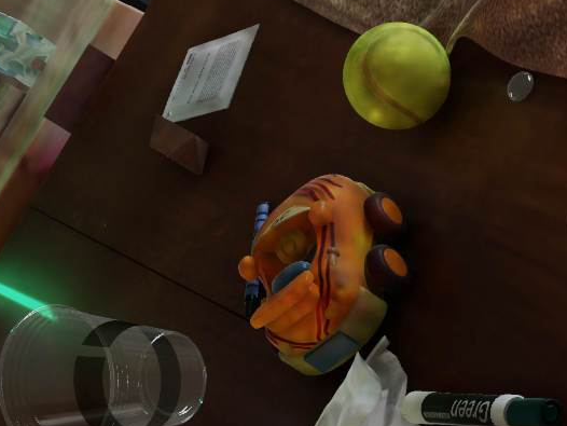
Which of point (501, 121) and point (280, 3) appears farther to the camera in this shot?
point (280, 3)

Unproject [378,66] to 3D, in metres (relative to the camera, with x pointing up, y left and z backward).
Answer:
(0.086, -0.056, -2.015)

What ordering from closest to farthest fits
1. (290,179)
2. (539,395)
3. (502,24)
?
(539,395) < (502,24) < (290,179)

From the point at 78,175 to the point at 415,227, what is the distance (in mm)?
440

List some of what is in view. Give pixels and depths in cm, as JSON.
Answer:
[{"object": "small white printed packet", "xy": [203, 64], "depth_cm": 231.4}, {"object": "clear plastic cup", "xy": [147, 366], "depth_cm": 206.3}, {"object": "yellow tennis ball", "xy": [406, 87], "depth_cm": 201.4}, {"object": "green marker", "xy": [482, 413], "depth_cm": 182.8}]

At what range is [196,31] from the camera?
235.5cm

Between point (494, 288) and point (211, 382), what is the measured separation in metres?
0.257

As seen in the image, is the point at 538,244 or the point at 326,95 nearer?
the point at 538,244

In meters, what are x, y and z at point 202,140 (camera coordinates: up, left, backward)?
(0.048, 0.054, -2.246)

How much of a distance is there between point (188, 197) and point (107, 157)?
138 millimetres

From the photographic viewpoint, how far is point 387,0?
84.55 inches

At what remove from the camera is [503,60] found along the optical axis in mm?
2023

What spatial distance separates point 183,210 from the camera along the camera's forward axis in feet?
7.347

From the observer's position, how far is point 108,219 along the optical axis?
2.317 meters

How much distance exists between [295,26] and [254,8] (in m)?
0.066

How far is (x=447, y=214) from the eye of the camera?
1987mm

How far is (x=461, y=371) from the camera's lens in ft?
6.215

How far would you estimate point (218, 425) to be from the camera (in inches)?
81.44
